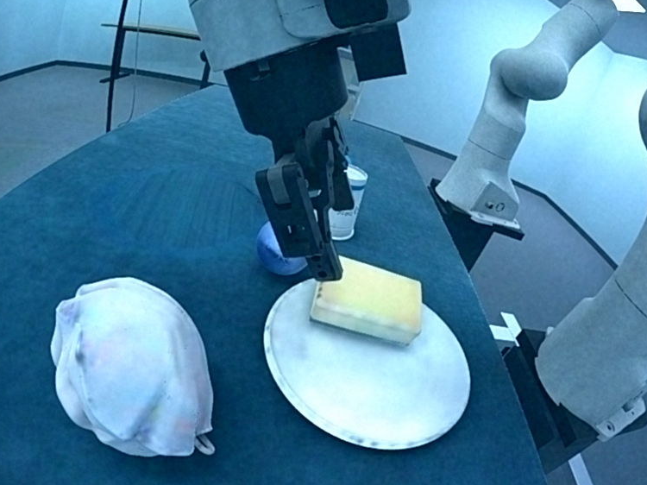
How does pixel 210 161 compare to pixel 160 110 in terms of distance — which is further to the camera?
pixel 160 110

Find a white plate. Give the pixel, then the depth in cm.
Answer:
[325,369], 28.4 cm

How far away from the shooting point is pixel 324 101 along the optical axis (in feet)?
0.627

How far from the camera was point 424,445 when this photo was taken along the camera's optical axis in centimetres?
24.1

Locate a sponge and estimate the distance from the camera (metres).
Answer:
[361, 306], 0.311 metres

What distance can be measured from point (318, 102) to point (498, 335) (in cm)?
135.2

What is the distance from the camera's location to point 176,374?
0.155 metres

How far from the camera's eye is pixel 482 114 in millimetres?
623

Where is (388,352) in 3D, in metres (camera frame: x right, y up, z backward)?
(0.063, -0.108, -0.320)

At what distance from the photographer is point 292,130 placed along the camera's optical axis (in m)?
0.195

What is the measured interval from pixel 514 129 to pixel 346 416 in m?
0.622

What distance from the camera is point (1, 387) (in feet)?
0.536

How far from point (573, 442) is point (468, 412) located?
0.437ft

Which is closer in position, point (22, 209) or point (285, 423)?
point (285, 423)

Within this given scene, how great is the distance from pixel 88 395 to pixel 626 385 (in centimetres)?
44.3

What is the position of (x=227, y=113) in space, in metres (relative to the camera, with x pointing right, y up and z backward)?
(-0.254, 0.330, -0.822)

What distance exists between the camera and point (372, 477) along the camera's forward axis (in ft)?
0.688

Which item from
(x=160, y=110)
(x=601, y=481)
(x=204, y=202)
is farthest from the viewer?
(x=601, y=481)

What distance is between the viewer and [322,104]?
19.1 cm
